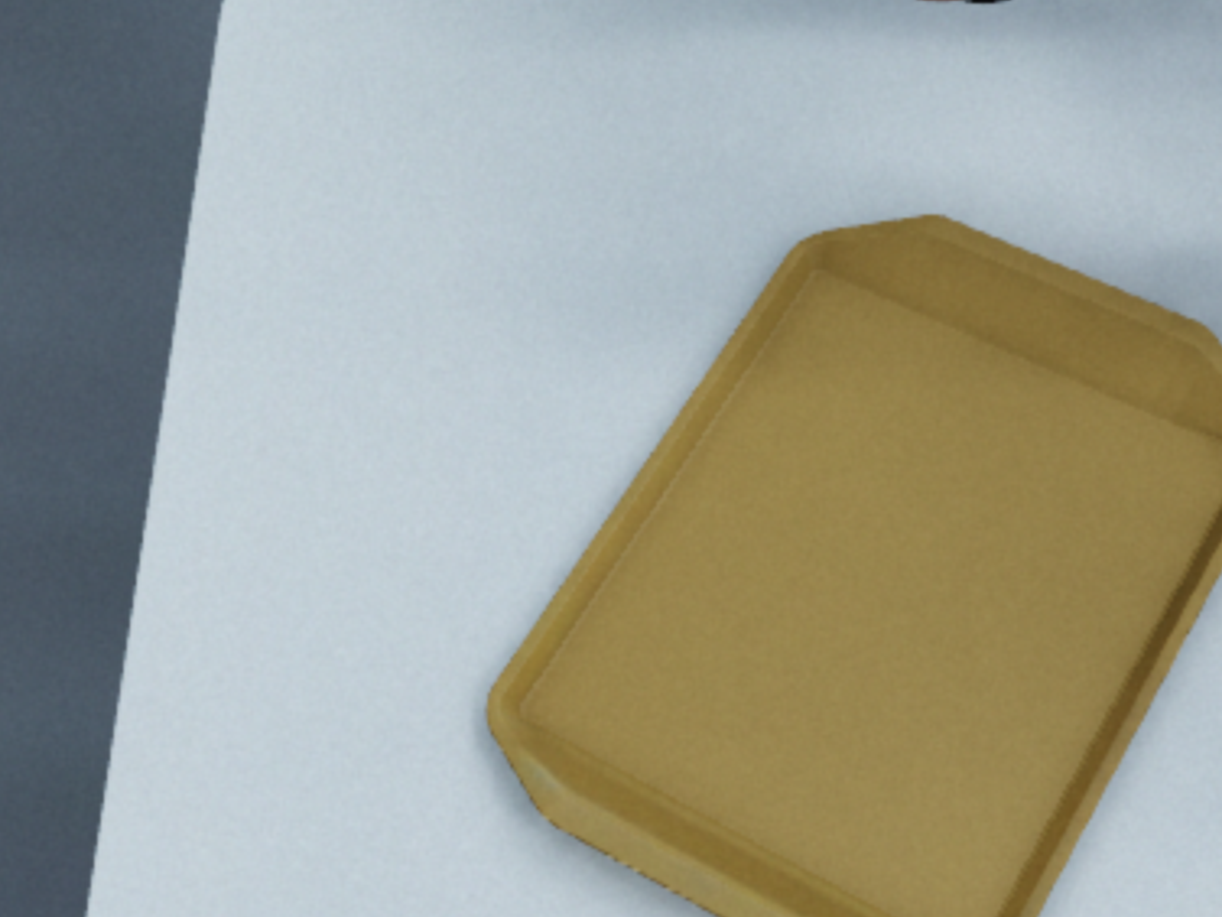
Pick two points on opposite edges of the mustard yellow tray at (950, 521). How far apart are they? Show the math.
Actual size: about 31.2 cm
Edge pixels: (650, 454), (1143, 720)
Size in pixels = sqrt((1143 - 650)^2 + (720 - 454)^2) = 560 px
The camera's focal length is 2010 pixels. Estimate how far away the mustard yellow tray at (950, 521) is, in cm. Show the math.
Depth = focal length * actual size / size in pixels = 2010 * 31.2 / 560 = 112.0 cm
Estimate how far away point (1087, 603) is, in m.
1.11
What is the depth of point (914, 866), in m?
1.05
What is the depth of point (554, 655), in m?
1.12
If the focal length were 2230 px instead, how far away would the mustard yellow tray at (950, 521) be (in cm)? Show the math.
Depth = focal length * actual size / size in pixels = 2230 * 31.2 / 560 = 124.2 cm
